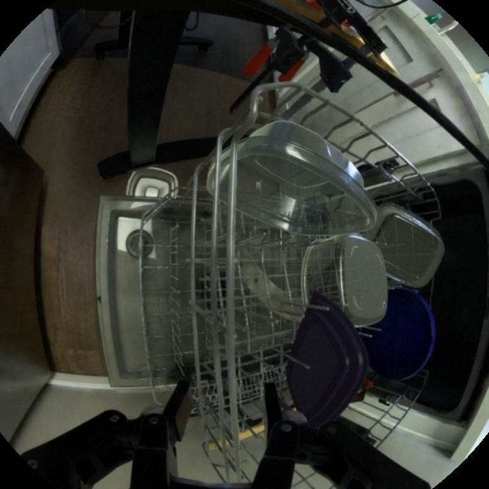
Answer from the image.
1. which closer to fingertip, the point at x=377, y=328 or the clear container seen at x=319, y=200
the clear container seen at x=319, y=200
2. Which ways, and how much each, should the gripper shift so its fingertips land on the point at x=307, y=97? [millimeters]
right: 129 mm, then up: 376 mm, then forward: 185 mm
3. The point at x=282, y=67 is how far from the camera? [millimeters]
approximately 213 mm
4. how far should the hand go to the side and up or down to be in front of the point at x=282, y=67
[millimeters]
right: 62 mm, then up: 335 mm
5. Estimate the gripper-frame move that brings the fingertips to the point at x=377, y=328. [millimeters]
right: 288 mm, then down: 67 mm, then forward: 252 mm
